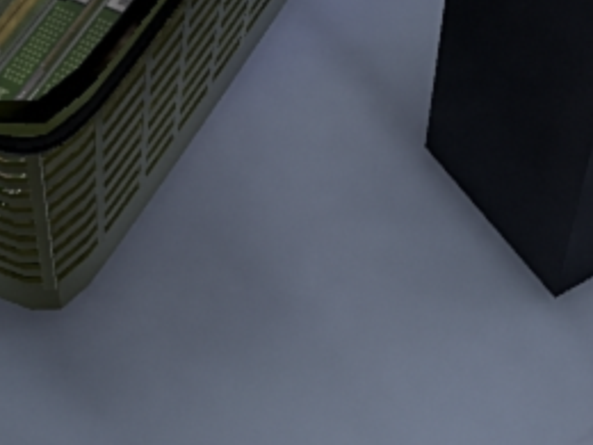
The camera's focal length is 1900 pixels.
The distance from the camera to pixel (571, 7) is 96.6 centimetres.
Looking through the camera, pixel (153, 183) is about 115.1 centimetres away.
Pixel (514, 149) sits 108.9 centimetres from the camera.
